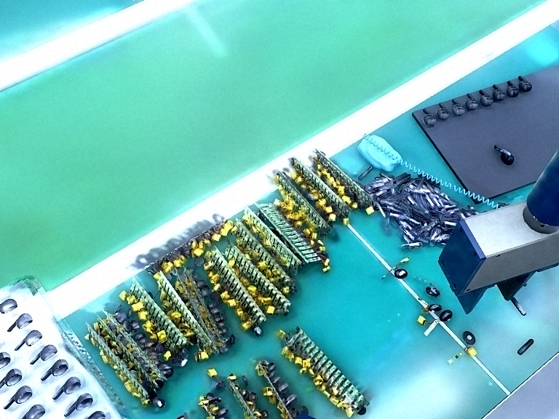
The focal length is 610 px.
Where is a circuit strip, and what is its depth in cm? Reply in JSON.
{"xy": [185, 247], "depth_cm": 80.6}
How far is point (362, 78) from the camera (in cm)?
100.5
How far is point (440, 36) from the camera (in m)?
1.061
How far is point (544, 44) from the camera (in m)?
1.040
